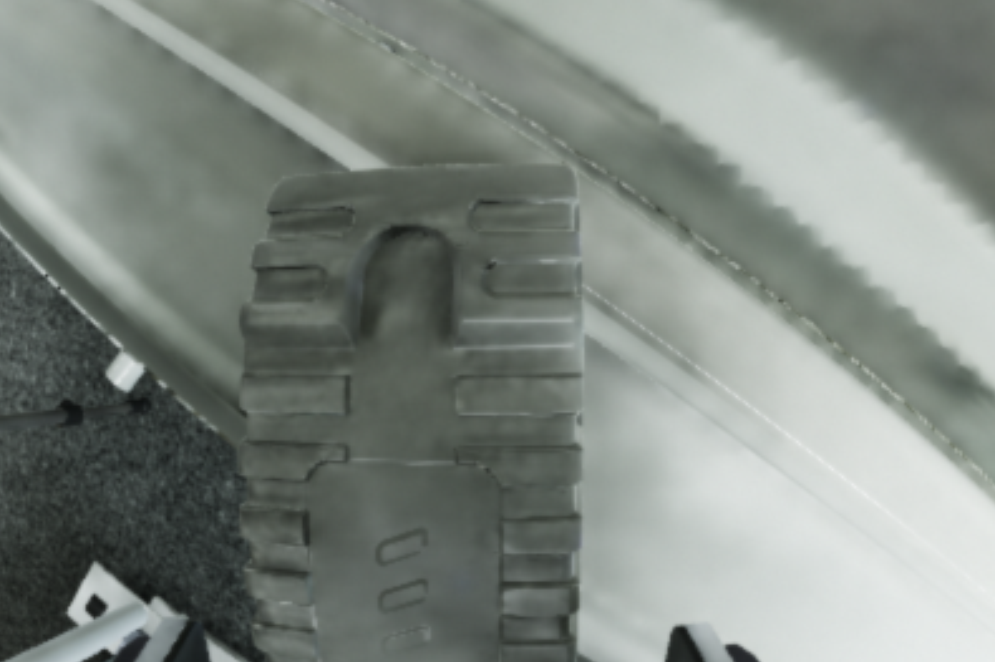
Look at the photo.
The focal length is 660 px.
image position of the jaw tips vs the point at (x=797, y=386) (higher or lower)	lower
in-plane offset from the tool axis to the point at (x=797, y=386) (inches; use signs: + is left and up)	(-3, +2)
